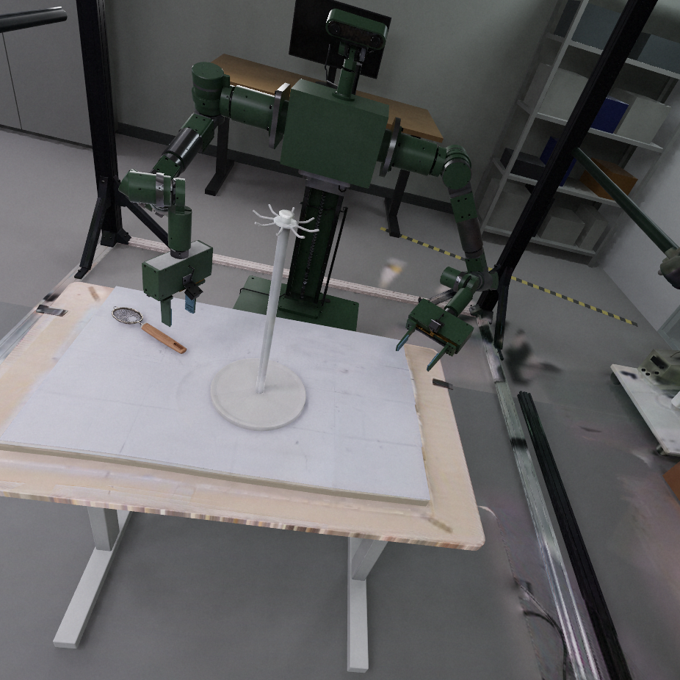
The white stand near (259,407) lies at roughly 975 mm from the camera.
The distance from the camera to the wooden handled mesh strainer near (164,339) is 1061 mm.
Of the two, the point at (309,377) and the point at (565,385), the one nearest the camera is the point at (309,377).
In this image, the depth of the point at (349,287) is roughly 2602 mm.
